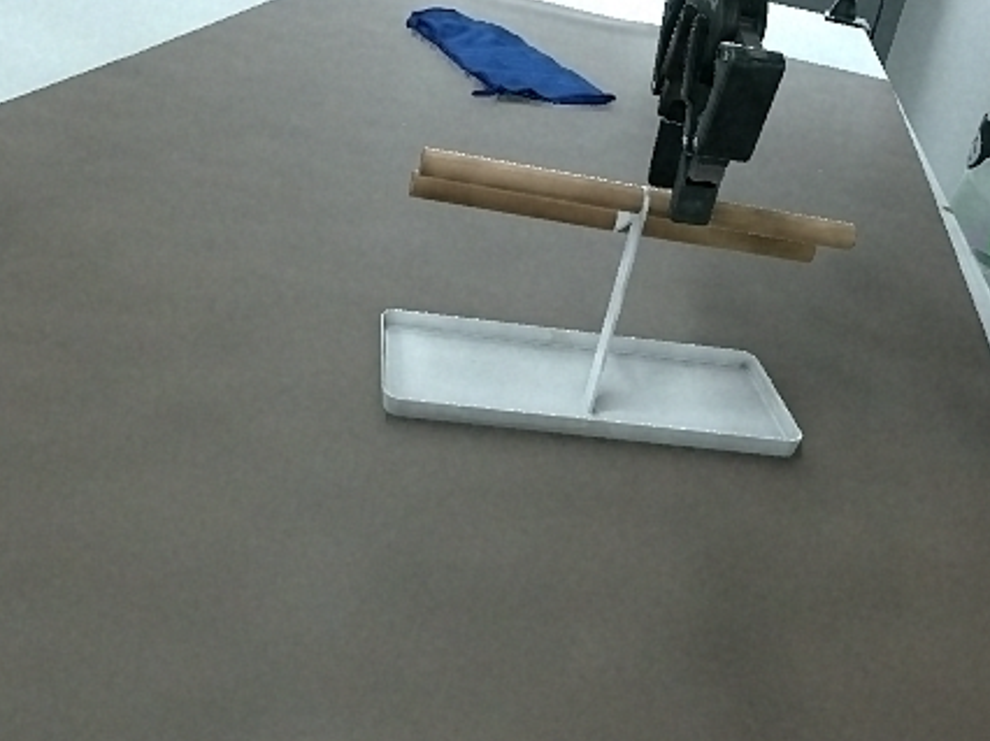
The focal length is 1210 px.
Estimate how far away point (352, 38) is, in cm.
140.7
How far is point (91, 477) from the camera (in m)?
0.564
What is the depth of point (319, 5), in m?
1.528
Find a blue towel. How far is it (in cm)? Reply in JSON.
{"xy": [493, 54], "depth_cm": 144.1}
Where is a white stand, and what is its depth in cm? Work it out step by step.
Location: (661, 389)
Edges: (590, 436), (635, 186)
Span in the image = √((635 - 590)² + (436 - 186)²) = 254 px
True span ≈ 14.1 cm
Distance from the camera = focal length · true span / span in the image = 1210 · 14.1 / 254 = 67.2 cm
